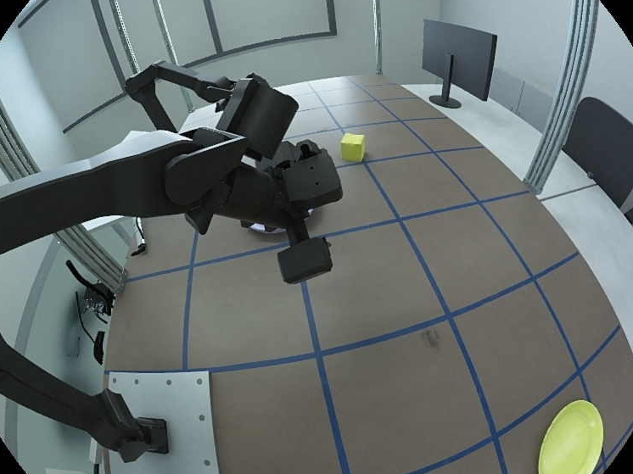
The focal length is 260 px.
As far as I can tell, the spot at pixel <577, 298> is 35.2cm from the camera.
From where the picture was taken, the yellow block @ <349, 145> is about 68.5cm away.
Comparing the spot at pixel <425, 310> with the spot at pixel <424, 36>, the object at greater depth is the spot at pixel <424, 36>.
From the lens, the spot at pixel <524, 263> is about 43.7cm away.
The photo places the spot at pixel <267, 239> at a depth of 56.3cm.
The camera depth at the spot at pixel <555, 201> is 65.6cm.
